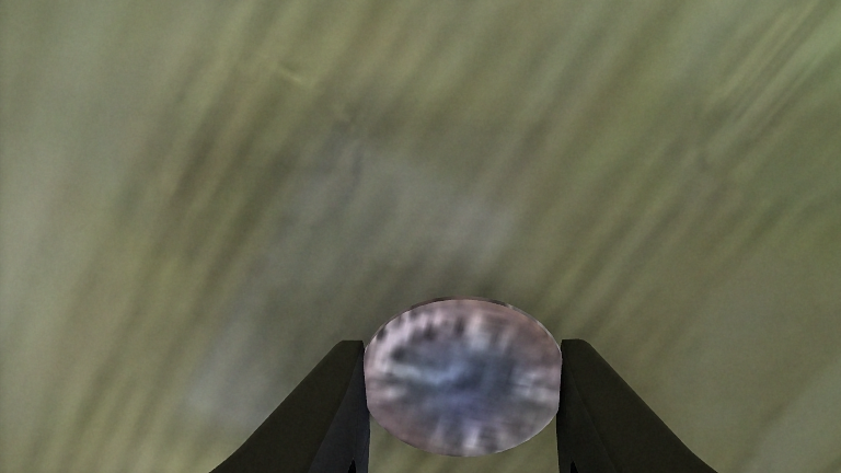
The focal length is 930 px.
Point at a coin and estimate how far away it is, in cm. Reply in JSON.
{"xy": [450, 355], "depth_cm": 11.1}
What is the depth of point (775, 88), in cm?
11.8
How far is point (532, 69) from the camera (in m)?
0.118
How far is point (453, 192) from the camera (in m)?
0.128
